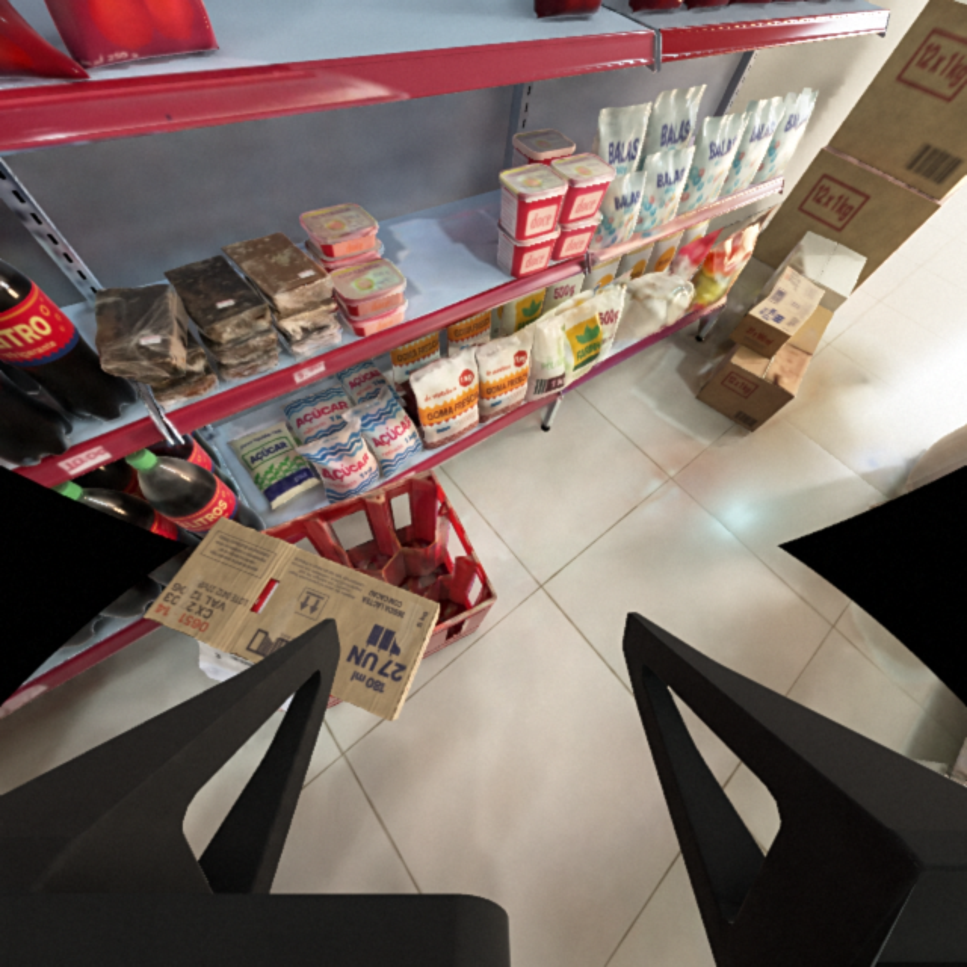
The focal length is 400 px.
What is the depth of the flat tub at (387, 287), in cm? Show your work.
True size ≈ 11.7 cm
Opposite edges: (337, 296), (403, 276)
Size in the image = √((403 − 337)² + (296 − 276)²) = 69 px
Depth = focal length × true size ÷ size in the image = 400 × 11.7 ÷ 69 = 67.8 cm
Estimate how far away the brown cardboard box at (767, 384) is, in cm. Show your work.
True size ≈ 27.0 cm
Opposite edges: (723, 358), (791, 399)
Size in the image = √((791 − 723)² + (399 − 358)²) = 79 px
Depth = focal length × true size ÷ size in the image = 400 × 27.0 ÷ 79 = 136.7 cm
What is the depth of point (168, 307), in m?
0.516
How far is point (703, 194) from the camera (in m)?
1.013
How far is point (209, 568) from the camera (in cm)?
59.0
